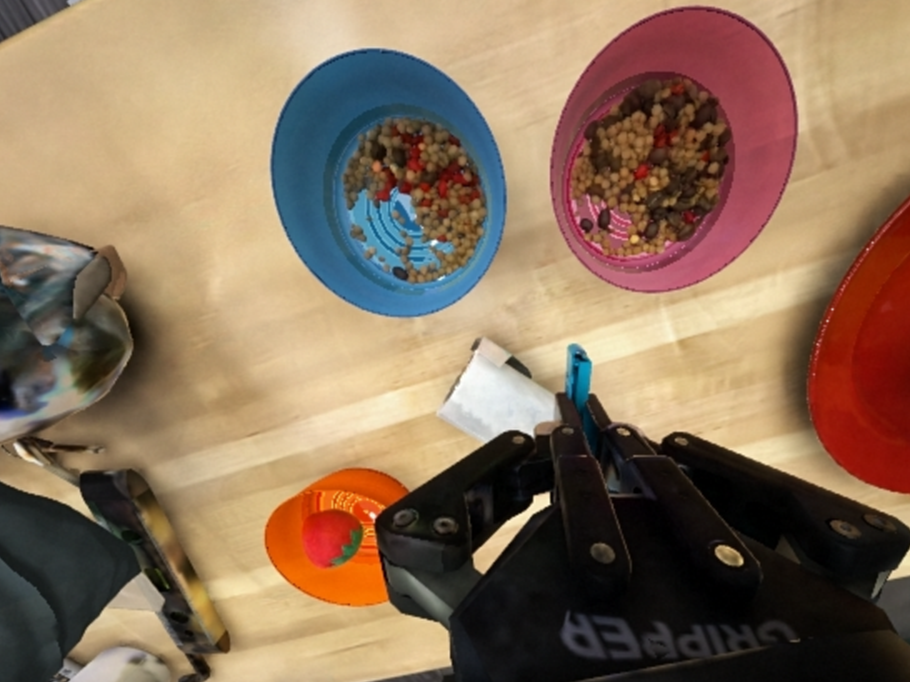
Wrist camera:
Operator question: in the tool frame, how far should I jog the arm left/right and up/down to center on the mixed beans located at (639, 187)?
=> right 4.5cm, up 10.9cm
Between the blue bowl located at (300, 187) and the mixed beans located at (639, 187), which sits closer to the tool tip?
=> the mixed beans
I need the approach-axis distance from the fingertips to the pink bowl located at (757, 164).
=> 6.5cm
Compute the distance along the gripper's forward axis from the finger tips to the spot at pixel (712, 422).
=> 9.2cm
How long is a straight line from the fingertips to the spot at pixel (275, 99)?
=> 24.7cm
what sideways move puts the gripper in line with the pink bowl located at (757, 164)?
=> right 10.1cm
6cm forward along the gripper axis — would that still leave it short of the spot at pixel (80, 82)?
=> yes
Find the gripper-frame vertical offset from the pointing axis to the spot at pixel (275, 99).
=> up 15.5cm
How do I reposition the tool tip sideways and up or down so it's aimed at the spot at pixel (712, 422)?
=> right 13.1cm, down 5.5cm
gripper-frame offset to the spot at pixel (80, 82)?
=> left 28.0cm, up 16.3cm, forward 9.1cm
